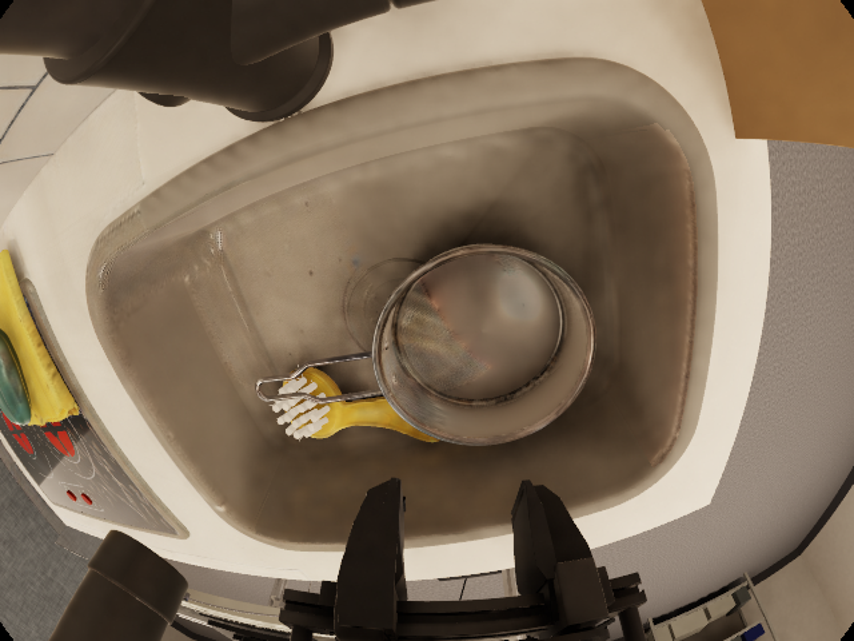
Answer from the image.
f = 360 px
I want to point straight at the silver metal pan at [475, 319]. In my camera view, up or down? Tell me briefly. Shift up.
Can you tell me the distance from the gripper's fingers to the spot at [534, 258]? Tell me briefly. It measures 9.0 centimetres.
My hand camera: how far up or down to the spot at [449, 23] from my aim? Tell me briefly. Approximately 13.6 centimetres up.
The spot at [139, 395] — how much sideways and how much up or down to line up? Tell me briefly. Shift 13.9 centimetres left and 1.4 centimetres up.
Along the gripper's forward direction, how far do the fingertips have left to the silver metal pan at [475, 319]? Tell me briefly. Approx. 8.7 centimetres.
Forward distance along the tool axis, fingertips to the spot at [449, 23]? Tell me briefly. Roughly 3.8 centimetres.
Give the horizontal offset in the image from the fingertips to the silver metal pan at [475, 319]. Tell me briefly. Roughly 1.3 centimetres right.
